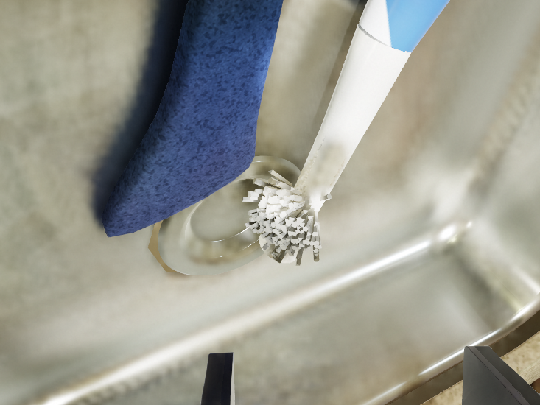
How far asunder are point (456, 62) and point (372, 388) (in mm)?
265

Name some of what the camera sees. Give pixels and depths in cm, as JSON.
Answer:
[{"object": "blue sponge", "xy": [219, 129], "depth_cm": 28.7}]

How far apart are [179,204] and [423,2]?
17.5cm

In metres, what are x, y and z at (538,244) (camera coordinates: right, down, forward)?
(0.240, 0.037, 0.468)

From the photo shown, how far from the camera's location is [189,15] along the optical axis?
0.772 feet

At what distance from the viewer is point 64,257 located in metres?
0.32

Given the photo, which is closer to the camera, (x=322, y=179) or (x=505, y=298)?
(x=322, y=179)

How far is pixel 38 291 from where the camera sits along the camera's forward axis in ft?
1.08

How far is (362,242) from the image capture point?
487mm

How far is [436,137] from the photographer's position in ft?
1.40

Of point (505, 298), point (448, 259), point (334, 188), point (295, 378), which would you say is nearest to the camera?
point (334, 188)

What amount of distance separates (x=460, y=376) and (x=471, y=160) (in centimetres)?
26.5

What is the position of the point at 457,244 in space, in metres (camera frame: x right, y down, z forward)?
(0.191, 0.042, 0.533)

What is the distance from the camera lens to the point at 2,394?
0.38 m

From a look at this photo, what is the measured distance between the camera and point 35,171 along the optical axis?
271 millimetres

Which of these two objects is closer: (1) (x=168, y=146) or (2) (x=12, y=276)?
(1) (x=168, y=146)

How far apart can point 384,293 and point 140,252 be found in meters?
0.25

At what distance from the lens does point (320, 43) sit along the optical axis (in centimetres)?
30.3
